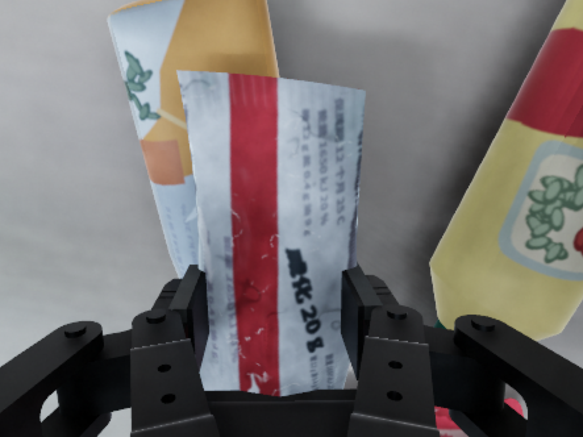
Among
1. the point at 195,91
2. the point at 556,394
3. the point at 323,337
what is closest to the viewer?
the point at 556,394

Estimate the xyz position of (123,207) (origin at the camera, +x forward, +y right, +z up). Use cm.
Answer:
(21.6, -8.5, 0.6)

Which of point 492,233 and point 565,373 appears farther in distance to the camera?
point 492,233

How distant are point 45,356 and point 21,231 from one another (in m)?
0.15

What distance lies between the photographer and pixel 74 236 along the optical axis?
21.9 centimetres

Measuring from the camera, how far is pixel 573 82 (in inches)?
6.52

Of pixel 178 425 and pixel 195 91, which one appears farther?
pixel 195 91

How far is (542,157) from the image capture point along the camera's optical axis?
171 millimetres

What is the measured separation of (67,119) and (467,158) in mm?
192

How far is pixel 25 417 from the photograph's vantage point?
0.08 meters

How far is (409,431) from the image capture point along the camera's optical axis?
6.4 centimetres

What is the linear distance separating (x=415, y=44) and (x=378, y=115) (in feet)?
0.11

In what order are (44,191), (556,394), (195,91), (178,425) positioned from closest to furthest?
(178,425)
(556,394)
(195,91)
(44,191)

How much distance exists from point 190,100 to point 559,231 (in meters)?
0.14

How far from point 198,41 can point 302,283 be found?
8.6 cm

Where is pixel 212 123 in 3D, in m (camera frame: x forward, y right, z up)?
(0.130, -0.024, 0.029)

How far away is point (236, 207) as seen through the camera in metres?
0.13

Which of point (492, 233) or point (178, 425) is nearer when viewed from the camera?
point (178, 425)

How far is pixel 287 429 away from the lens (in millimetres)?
76

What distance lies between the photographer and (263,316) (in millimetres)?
144

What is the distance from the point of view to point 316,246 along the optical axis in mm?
139

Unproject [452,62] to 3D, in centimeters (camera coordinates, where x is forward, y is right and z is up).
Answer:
(20.3, 7.1, 7.0)

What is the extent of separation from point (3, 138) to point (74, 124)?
3.6 cm
